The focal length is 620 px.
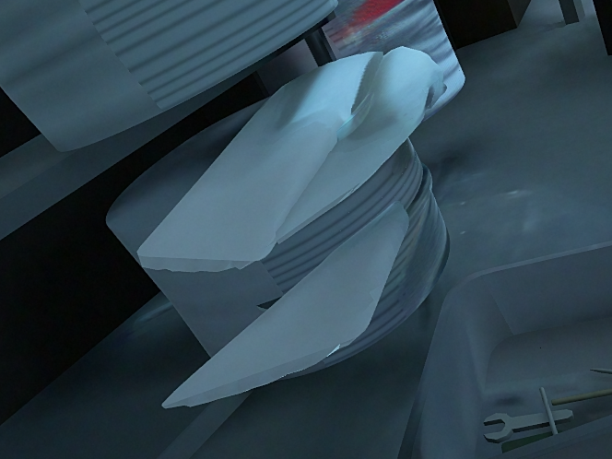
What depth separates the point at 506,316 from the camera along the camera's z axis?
68.6cm

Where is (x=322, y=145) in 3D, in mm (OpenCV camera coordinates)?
(16, -82, 603)

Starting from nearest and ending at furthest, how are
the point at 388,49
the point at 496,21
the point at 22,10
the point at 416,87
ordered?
the point at 22,10
the point at 416,87
the point at 388,49
the point at 496,21

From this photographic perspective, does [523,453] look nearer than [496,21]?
Yes

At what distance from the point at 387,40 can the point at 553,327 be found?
1.714ft

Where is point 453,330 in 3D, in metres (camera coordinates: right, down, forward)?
(0.153, 0.105, 0.634)

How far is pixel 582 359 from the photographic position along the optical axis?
24.21 inches

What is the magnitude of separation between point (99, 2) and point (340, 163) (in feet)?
0.83

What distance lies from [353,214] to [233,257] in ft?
0.56

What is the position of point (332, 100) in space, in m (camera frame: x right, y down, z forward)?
(0.028, -0.137, 0.656)

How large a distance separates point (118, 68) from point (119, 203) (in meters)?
0.26

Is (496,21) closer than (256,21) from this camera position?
No

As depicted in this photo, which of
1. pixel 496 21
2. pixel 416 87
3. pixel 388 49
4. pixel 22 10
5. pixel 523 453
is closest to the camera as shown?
pixel 523 453

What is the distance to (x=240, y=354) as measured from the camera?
1.670 feet

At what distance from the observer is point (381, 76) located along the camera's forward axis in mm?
701

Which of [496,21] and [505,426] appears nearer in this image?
[505,426]

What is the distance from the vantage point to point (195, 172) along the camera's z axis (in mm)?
749

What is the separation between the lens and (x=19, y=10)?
0.57 meters

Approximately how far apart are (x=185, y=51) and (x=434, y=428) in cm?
40.8

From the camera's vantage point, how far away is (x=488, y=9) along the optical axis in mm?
1772

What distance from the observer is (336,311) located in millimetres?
486

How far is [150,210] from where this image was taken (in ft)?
2.29

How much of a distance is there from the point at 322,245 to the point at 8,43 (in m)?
0.35
